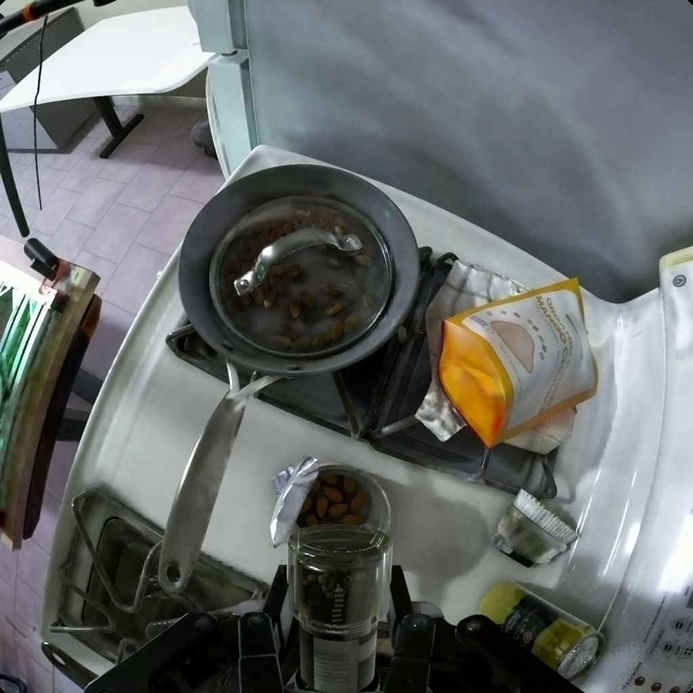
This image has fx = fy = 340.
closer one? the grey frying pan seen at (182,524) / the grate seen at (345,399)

The grey frying pan is the nearer one.

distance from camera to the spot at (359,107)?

12.4 inches, roughly.

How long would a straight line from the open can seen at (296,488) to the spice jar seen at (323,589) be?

5.3 inches

